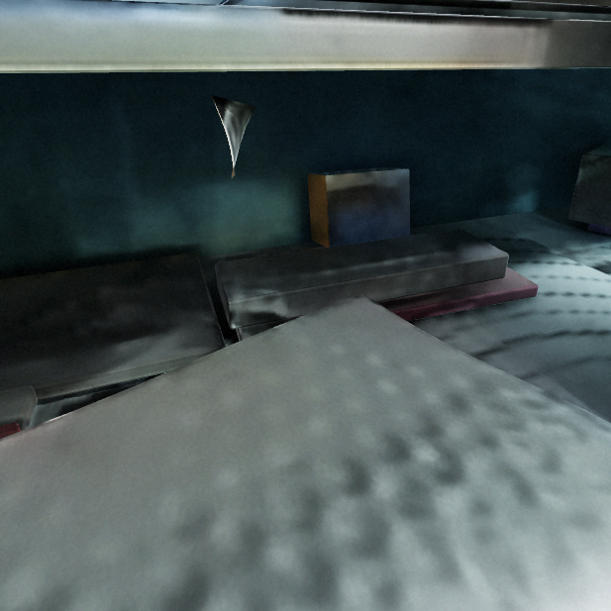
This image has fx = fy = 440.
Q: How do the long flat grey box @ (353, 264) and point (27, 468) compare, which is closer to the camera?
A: Point (27, 468).
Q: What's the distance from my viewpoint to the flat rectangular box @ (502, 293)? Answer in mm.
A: 152mm.
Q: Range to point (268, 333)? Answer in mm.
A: 105mm.
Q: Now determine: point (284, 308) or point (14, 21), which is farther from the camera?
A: Point (284, 308).
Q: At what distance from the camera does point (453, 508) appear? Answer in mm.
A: 64mm.
